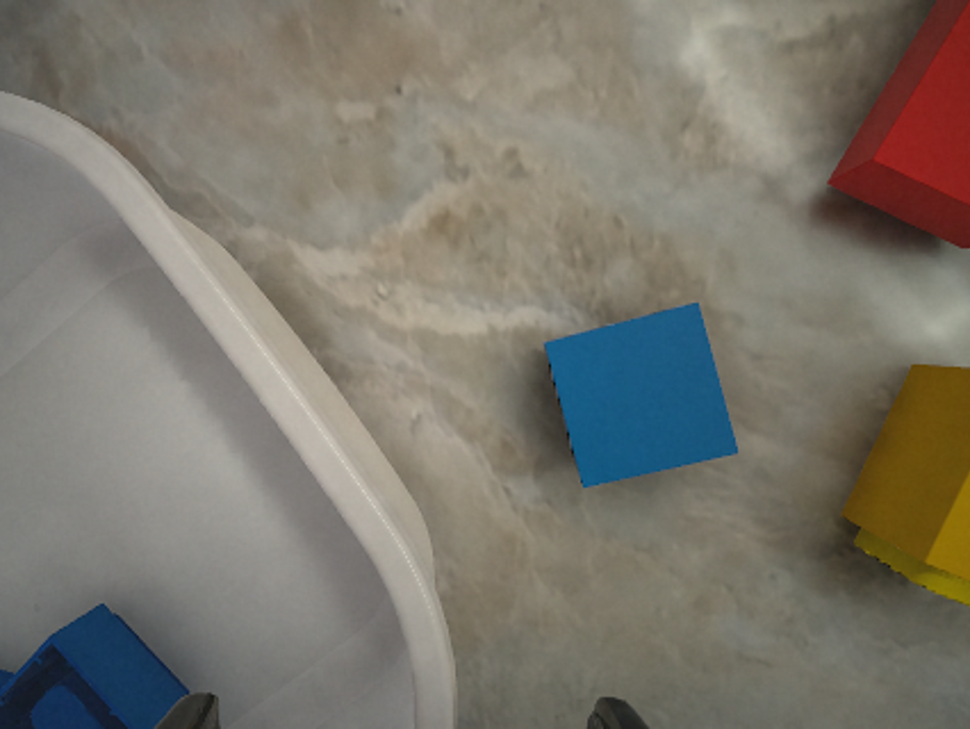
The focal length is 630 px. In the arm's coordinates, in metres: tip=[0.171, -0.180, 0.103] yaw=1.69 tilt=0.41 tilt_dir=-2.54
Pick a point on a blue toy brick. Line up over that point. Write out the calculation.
Blue toy brick: pixel (613, 427)
Where the gripper would land: (419, 682)
Gap right in the image ≈ 0.034 m
Gap up in the image ≈ 0.040 m
Image right, in the arm's axes = (cos(yaw), sin(yaw)) = (cos(1.69), sin(1.69)) = (-0.119, 0.993)
Image up, in the arm's axes = (-sin(yaw), cos(yaw)) = (-0.993, -0.119)
Move = gap right × image right + gap up × image up = 0.034 × (-0.119, 0.993) + 0.040 × (-0.993, -0.119) = (-0.044, 0.029) m
Target = tip + move = (0.171, -0.180) + (-0.044, 0.029) = (0.127, -0.151) m
Distance to move = √((-0.044)² + 0.029²) = 0.053 m
Already lined up (within 0.02 m)? 0.053 ≥ 0.02, so no
